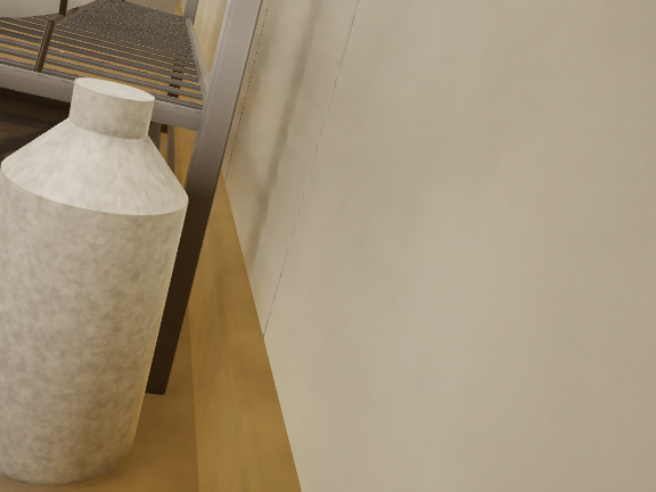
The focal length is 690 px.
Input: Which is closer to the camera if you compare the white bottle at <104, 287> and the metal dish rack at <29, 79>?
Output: The white bottle is closest.
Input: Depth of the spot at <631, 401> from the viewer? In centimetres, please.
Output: Its depth is about 7.9 centimetres.
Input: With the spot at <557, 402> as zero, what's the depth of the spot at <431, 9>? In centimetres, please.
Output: Approximately 6.8 centimetres.
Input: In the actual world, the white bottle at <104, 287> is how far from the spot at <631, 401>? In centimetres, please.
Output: It's about 16.2 centimetres.
